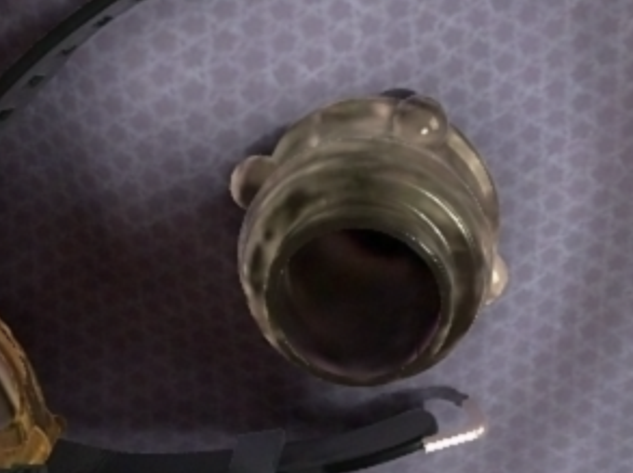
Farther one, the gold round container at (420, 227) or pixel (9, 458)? Pixel (9, 458).
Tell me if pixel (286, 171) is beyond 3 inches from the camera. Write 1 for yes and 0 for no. 1
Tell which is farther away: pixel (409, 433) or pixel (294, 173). Pixel (409, 433).
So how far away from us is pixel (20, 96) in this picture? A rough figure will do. Approximately 6 inches.
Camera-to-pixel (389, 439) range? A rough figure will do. Approximately 7 inches.
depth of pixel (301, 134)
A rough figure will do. Approximately 6 inches.
